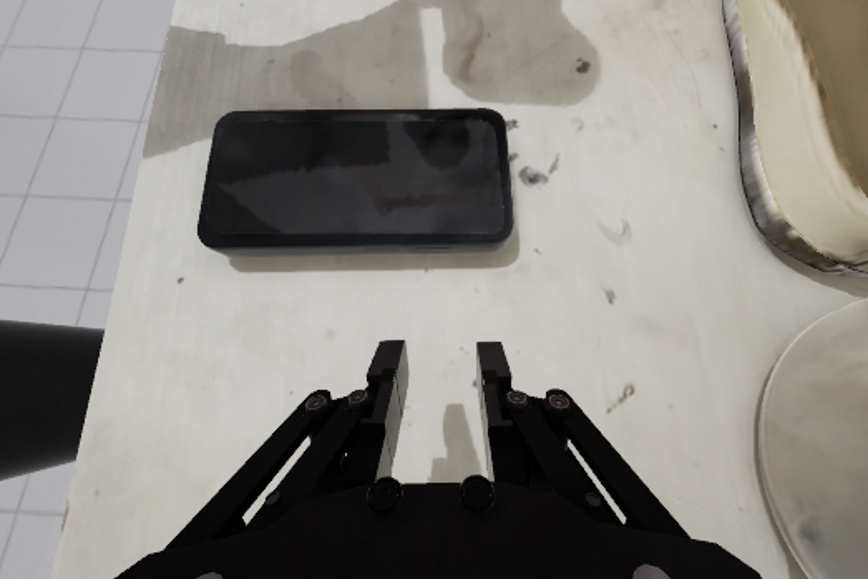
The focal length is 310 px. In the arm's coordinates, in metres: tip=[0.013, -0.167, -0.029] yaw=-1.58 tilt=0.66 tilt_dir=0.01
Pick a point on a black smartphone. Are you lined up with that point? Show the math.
Black smartphone: pixel (399, 158)
Going straight down, the gripper lands at: (445, 358)
Offset right in the picture: about -0.025 m
Offset up in the picture: about 0.105 m
Picture right, in the arm's axes = (cos(yaw), sin(yaw)) = (cos(-1.58), sin(-1.58)) = (-0.009, -1.000)
Picture up, in the arm's axes = (-sin(yaw), cos(yaw)) = (1.000, -0.009)
Move = offset right * picture right + offset up * picture up = -0.025 * (-0.009, -1.000) + 0.105 * (1.000, -0.009) = (0.105, 0.024) m
New position = tip + move = (0.013, -0.167) + (0.105, 0.024) = (0.118, -0.143) m
Distance to move = sqrt(0.105^2 + 0.024^2) = 0.108 m
Lined up (within 0.02 m)? 0.108 >= 0.02, so no
